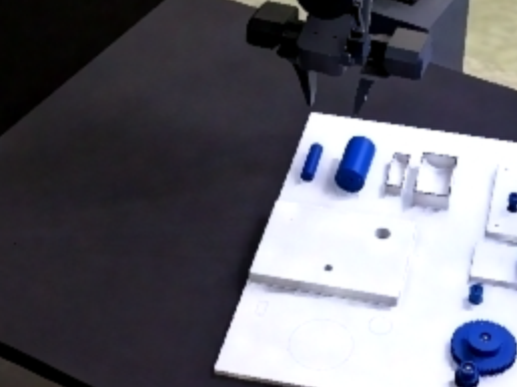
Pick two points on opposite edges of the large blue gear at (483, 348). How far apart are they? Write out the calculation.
Actual size ≈ 5.2 cm
Opposite edges: (483, 321), (483, 374)
Size in pixels = 374 − 321 = 53 px
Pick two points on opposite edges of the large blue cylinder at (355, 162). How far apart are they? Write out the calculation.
Actual size ≈ 6.4 cm
Opposite edges: (345, 190), (365, 136)
Size in pixels = √((365 − 345)² + (190 − 136)²) = 58 px
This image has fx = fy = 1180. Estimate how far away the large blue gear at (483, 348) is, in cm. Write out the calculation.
Depth = focal length × actual size ÷ size in pixels = 1180 × 5.2 ÷ 53 = 115.8 cm
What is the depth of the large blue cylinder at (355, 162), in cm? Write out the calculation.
Depth = focal length × actual size ÷ size in pixels = 1180 × 6.4 ÷ 58 = 130.2 cm
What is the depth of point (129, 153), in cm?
133.1
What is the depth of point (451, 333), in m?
1.13
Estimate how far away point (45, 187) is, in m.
1.28
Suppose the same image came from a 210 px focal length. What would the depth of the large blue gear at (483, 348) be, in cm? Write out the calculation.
Depth = focal length × actual size ÷ size in pixels = 210 × 5.2 ÷ 53 = 20.6 cm
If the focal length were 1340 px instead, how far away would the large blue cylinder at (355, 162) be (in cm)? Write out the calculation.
Depth = focal length × actual size ÷ size in pixels = 1340 × 6.4 ÷ 58 = 147.9 cm
